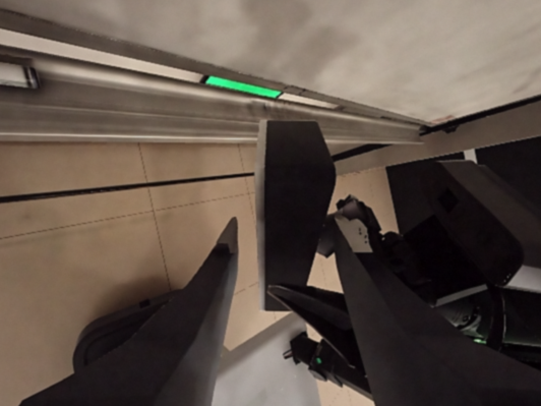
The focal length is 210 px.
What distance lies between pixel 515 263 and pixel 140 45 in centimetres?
28.6

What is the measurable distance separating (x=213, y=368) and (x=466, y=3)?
358 millimetres

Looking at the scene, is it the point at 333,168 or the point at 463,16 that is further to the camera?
the point at 463,16

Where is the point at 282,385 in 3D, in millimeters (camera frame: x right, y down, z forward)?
(29, 479, 565)

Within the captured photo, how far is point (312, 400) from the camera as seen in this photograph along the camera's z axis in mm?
625

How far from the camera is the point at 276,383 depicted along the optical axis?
1.818 feet

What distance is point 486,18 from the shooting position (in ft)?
0.783

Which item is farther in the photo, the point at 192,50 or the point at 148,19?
the point at 192,50

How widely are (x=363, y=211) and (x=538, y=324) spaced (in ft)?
0.393

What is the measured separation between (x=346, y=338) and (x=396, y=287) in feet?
0.343

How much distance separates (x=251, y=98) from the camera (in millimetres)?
307

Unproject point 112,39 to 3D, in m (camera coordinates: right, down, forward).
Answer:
(-0.131, -0.136, 0.171)

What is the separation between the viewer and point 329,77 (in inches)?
12.17

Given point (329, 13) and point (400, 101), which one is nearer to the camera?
point (329, 13)

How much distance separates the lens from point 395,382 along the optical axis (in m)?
0.068

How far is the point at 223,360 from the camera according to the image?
1.629 feet

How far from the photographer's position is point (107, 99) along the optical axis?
201 mm
